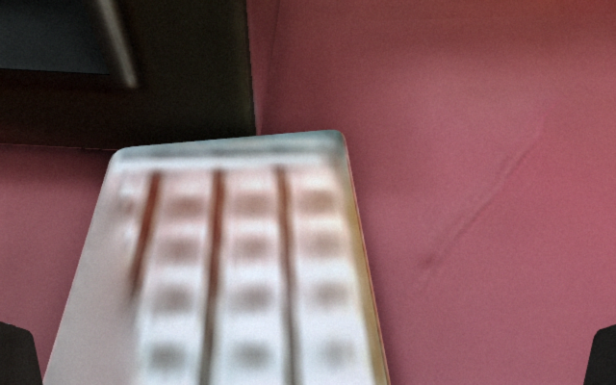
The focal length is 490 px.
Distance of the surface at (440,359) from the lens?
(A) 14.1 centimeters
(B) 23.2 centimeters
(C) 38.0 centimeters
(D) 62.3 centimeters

A

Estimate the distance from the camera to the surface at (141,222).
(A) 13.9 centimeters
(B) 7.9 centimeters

A

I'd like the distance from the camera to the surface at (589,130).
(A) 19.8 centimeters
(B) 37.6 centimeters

A

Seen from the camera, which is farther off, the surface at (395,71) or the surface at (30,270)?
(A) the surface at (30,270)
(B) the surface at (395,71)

B

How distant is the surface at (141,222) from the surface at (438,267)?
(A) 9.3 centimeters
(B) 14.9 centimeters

A

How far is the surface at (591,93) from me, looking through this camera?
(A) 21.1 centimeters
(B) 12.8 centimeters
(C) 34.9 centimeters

A

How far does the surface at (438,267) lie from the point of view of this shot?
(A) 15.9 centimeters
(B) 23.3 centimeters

A

